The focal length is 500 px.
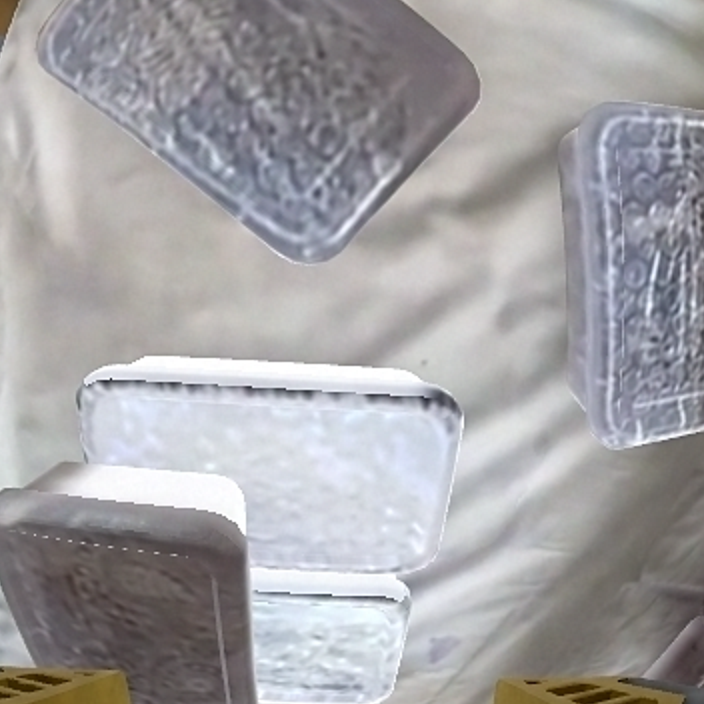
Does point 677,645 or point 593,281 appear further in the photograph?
point 677,645

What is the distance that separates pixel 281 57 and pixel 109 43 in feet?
0.192

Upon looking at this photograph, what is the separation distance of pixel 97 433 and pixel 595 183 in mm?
198

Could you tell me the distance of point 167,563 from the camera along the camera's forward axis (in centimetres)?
12.8

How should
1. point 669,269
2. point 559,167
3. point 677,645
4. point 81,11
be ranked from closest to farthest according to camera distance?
1. point 81,11
2. point 669,269
3. point 559,167
4. point 677,645

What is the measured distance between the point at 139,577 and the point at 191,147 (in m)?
0.133

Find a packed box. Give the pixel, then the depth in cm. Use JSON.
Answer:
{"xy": [683, 339], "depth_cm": 16.8}

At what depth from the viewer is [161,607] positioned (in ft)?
0.437

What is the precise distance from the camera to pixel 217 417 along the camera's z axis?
16.7cm

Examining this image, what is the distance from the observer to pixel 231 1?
129 millimetres

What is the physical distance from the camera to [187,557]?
0.126m

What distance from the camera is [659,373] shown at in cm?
17.2

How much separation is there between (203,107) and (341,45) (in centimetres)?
4.7

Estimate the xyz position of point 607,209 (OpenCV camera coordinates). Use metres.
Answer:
(0.088, -0.050, 0.153)

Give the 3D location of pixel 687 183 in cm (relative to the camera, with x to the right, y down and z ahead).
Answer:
(12.6, -6.6, 15.2)

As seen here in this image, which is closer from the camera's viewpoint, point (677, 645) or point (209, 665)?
point (209, 665)

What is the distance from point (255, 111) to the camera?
140mm

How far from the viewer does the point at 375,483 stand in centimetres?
17.7
